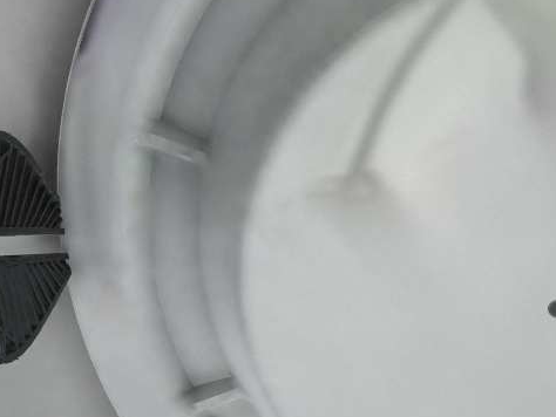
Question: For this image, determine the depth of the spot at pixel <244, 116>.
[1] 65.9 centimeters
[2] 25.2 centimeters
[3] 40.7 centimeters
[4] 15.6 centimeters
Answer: 4

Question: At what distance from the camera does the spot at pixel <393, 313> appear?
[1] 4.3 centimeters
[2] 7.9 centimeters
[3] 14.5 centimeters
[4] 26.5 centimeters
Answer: 3

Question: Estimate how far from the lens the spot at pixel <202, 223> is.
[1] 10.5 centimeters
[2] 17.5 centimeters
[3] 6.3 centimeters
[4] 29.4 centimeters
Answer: 2

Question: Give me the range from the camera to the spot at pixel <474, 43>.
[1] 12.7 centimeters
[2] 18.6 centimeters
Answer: 1

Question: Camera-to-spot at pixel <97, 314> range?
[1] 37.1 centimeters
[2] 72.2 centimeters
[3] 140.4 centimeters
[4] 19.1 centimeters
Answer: 4

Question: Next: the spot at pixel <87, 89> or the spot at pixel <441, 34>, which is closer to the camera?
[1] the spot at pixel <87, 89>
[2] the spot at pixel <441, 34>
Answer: 2

